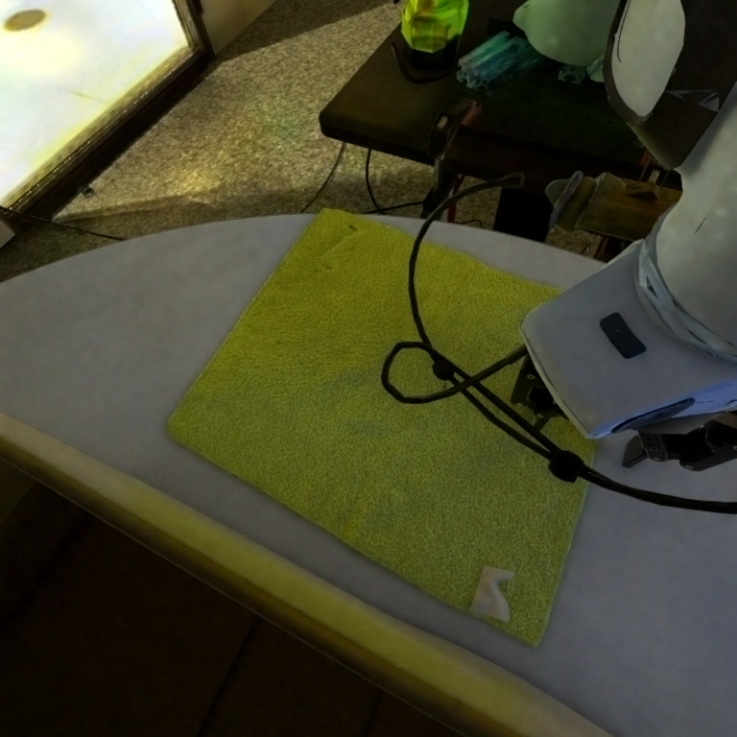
Estimate, in the real 3D scene, the distance from the point at (273,218) to the point at (642,601).
Answer: Approximately 51.9 cm
Looking at this photo, what's the depth of the point at (567,540)?
Answer: Approximately 34.4 cm
Which is farther out, the point at (375,83) or the point at (408,182)?
Answer: The point at (408,182)
What depth does the camera see the point at (273,218) at?
Answer: Approximately 54.1 cm
Looking at this photo, is the point at (642,601) or the point at (383,316) farther from where the picture was taken?
Answer: The point at (383,316)
What's the depth of the point at (35,728) in this frame?
Answer: Approximately 31.0 cm
